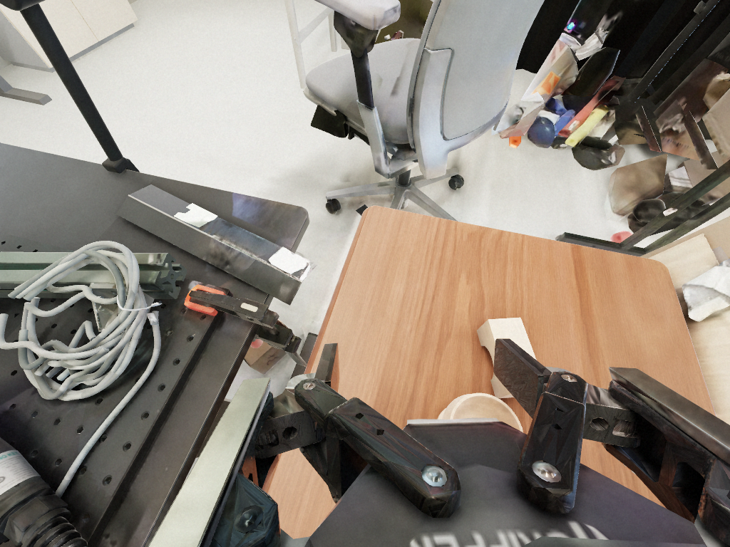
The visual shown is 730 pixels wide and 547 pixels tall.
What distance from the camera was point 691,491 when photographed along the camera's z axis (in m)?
0.082

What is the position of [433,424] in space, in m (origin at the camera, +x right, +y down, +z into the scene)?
(0.022, 0.048, 0.090)

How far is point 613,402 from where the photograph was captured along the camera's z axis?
10.1 centimetres

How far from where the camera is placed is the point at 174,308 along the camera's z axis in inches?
12.44

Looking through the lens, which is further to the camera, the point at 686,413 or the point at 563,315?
the point at 563,315

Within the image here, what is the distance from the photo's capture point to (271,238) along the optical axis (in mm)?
380

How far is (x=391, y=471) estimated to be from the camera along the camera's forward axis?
0.220 ft

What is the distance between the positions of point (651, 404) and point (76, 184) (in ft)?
2.171

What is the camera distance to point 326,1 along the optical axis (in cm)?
55.8

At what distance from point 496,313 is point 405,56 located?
3.349 ft

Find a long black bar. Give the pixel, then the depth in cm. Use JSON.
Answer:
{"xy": [163, 211], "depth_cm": 37.9}

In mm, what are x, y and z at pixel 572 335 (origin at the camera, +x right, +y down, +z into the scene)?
(198, 59, 266)

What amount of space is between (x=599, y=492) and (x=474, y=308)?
0.222m

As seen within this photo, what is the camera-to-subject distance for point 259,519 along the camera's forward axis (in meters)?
0.059

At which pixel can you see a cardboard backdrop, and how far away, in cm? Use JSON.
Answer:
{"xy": [720, 250], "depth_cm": 28.1}

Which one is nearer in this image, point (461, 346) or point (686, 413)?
point (686, 413)

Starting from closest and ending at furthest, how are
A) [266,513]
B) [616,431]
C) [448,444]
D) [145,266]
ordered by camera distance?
[266,513]
[448,444]
[616,431]
[145,266]

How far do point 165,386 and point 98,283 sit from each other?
0.127 m

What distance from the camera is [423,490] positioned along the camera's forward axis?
6.1cm

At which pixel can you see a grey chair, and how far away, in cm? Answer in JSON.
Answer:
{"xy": [441, 95], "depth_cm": 62.9}
